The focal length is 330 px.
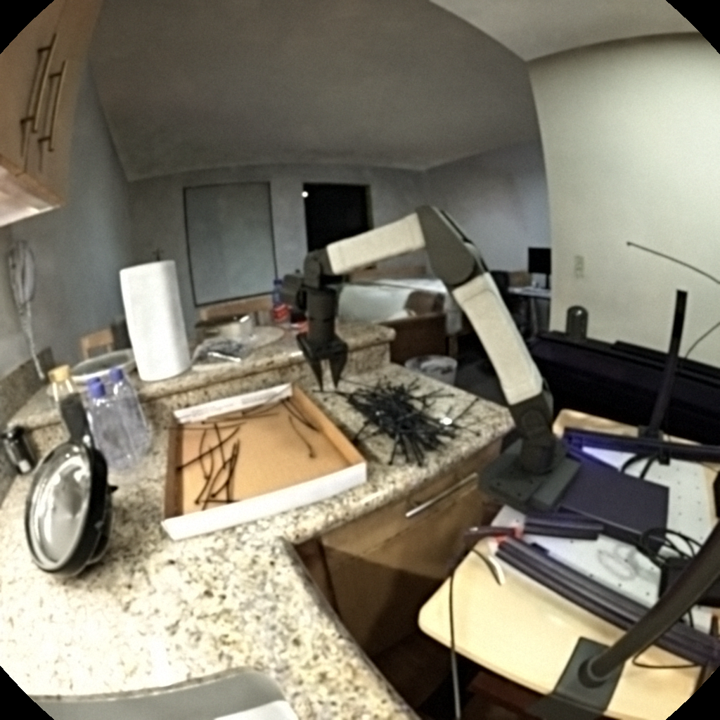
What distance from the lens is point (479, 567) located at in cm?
37.8

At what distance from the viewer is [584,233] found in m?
1.32

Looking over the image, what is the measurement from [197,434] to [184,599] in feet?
1.44

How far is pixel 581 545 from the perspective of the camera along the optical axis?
1.171 ft

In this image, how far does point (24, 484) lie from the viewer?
1.371ft

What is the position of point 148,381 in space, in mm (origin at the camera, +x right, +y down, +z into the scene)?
(-532, 54, 700)

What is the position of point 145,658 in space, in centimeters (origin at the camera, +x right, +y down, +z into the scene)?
(-23.3, 32.4, 18.9)

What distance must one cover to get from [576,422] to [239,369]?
870 mm

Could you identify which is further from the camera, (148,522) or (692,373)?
(692,373)

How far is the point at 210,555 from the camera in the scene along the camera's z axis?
35.7 centimetres

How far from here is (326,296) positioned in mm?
593

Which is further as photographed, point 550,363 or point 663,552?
point 550,363

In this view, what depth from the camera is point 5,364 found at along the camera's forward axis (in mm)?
507

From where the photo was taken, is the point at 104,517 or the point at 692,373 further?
the point at 692,373

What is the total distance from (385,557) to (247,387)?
536 mm

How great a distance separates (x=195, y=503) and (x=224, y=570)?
0.15m

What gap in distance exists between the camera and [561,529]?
0.38 m

